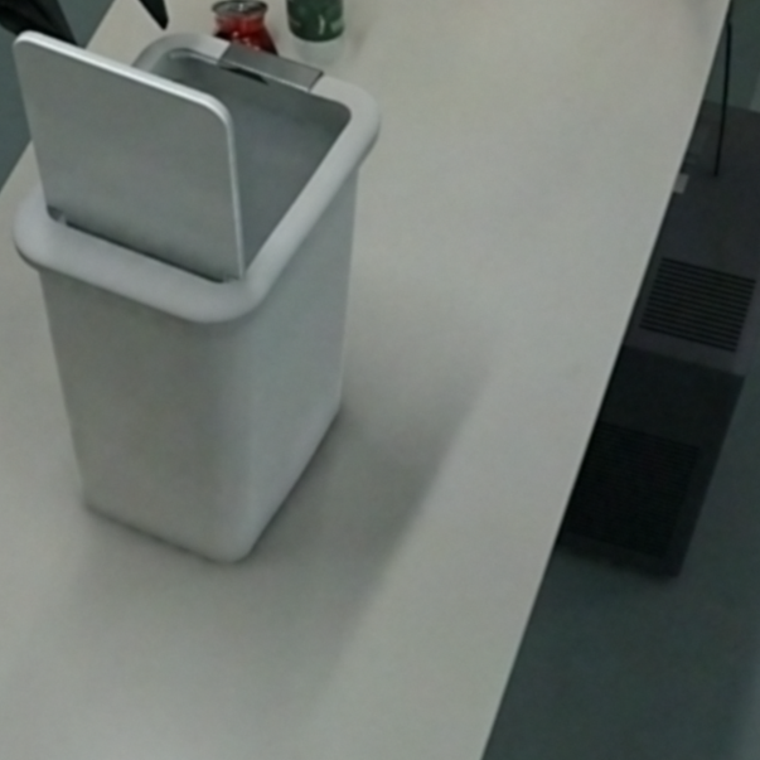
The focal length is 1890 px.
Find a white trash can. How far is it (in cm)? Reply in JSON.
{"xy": [184, 287], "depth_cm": 129.9}
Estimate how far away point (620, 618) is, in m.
2.429
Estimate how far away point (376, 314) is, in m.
1.727
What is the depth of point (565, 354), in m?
1.696
